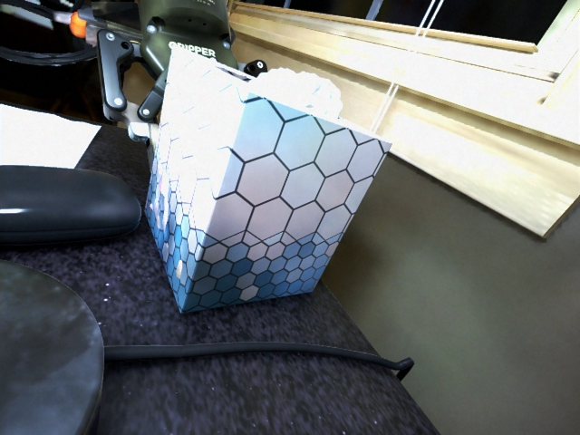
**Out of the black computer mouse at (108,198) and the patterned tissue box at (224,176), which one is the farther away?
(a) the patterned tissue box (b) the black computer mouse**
b

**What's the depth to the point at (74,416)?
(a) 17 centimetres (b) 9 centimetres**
b

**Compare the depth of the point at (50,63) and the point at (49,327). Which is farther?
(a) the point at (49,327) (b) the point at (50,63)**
b

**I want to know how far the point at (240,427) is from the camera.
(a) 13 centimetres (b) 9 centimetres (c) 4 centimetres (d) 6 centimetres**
a

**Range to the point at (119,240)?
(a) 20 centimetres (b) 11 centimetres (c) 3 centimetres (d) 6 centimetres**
a

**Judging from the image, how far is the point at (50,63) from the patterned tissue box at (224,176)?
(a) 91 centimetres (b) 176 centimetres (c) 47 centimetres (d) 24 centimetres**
d

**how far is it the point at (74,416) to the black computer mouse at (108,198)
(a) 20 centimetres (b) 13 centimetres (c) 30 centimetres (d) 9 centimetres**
b

